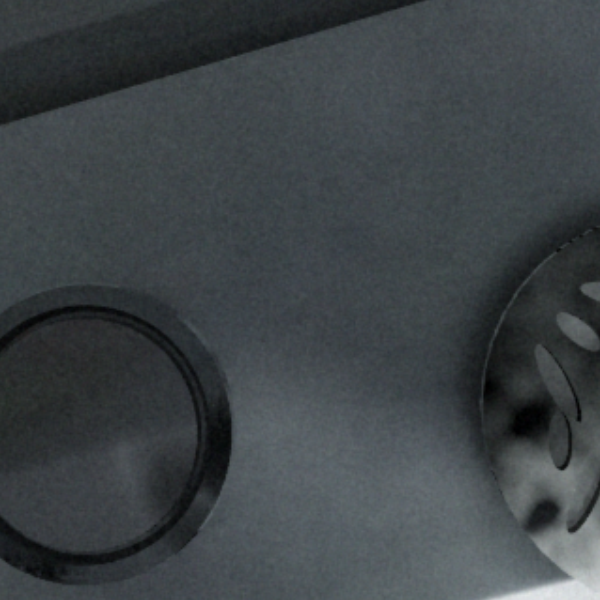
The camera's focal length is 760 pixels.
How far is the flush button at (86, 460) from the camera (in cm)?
16.2
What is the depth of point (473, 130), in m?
0.168
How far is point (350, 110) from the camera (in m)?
0.169
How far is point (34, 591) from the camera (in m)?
0.166
